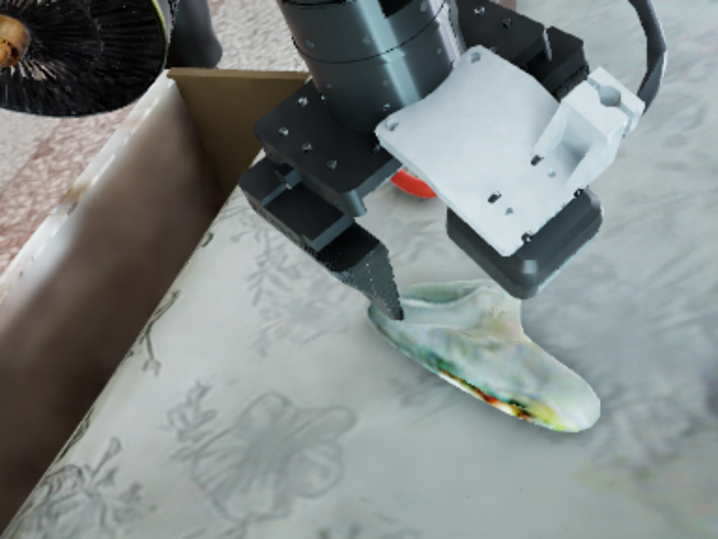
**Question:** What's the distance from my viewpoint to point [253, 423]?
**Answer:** about 49.1 centimeters

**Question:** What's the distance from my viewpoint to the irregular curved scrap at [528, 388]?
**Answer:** about 45.4 centimeters

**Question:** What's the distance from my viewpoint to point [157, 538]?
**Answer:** about 46.0 centimeters

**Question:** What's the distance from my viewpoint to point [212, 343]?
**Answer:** about 53.5 centimeters

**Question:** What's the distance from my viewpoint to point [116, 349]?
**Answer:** about 85.1 centimeters

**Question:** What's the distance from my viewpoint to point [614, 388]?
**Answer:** about 45.2 centimeters

